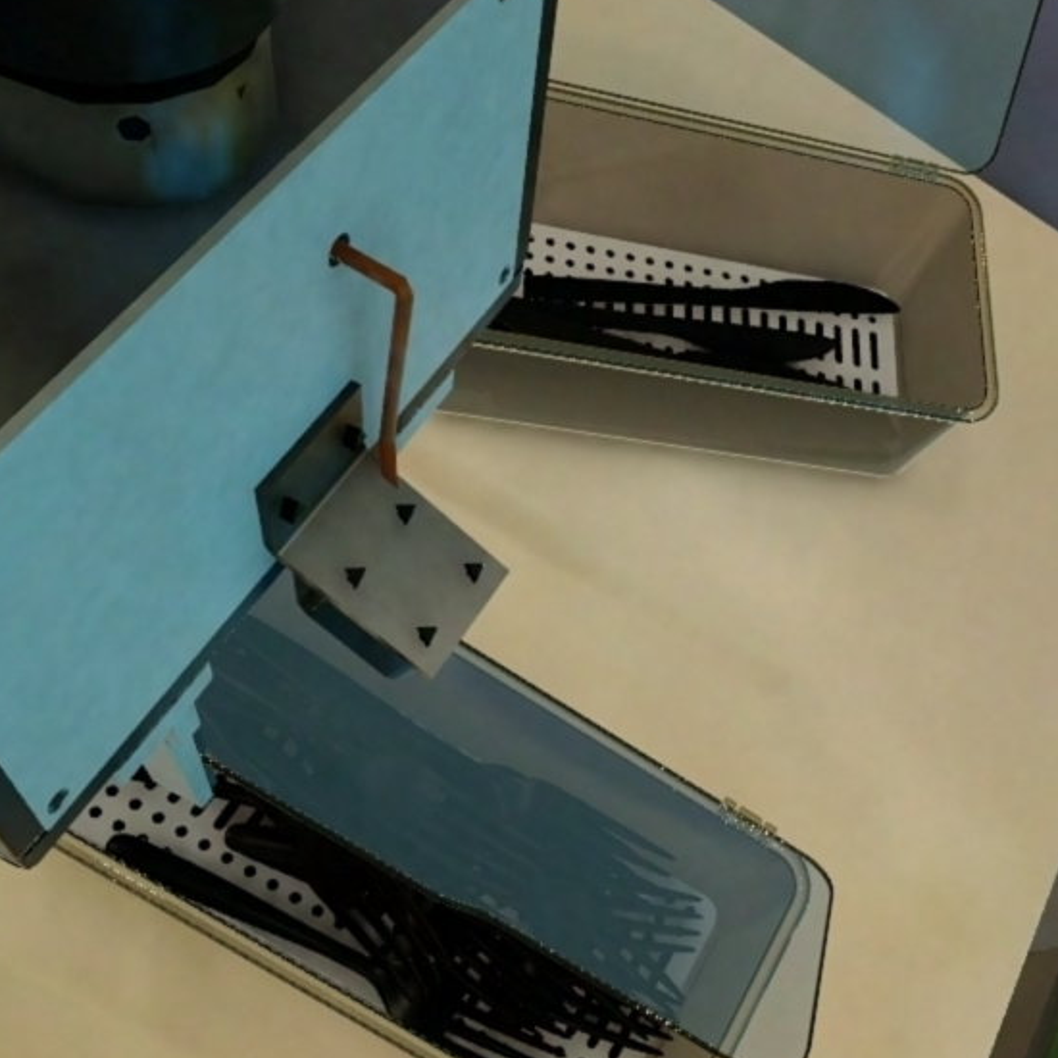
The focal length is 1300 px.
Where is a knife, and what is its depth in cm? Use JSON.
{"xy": [543, 285], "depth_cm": 49.9}
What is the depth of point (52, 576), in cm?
16.5
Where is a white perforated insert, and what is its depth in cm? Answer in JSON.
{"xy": [556, 256], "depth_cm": 50.9}
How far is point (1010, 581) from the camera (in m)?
0.539
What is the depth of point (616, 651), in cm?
47.6
